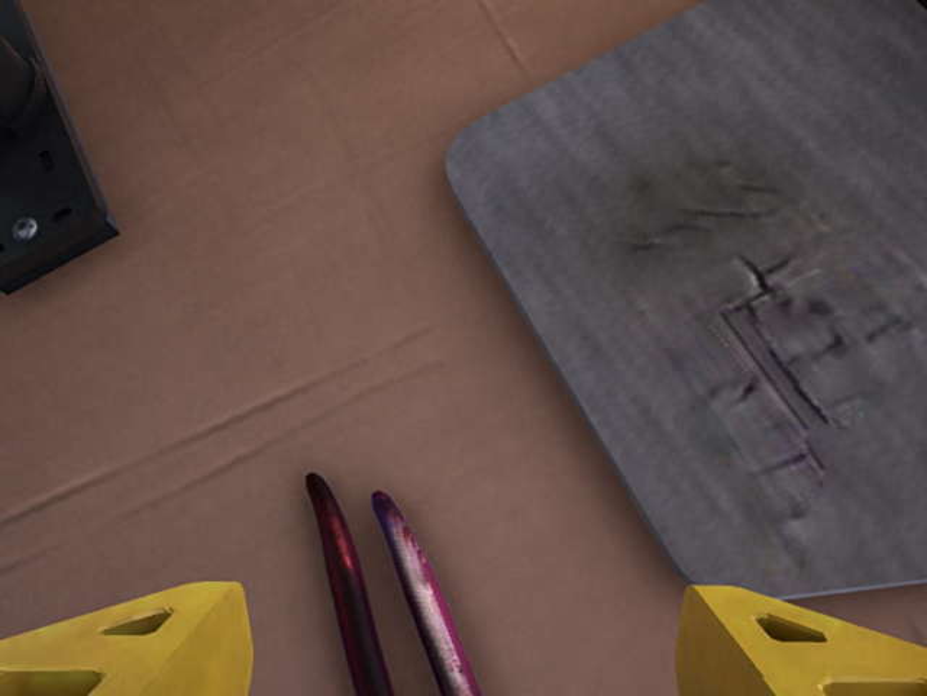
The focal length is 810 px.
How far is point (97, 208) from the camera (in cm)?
37.9
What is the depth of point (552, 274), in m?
0.342
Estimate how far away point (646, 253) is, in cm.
33.9
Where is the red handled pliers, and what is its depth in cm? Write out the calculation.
Position in the image: (365, 645)
Endpoints: (330, 590), (364, 580)
Size in the image = sqrt((364 - 330)^2 + (590 - 580)^2) = 35 px
True size ≈ 1.3 cm
Depth = focal length * true size / size in the image = 810 * 1.3 / 35 = 30.1 cm
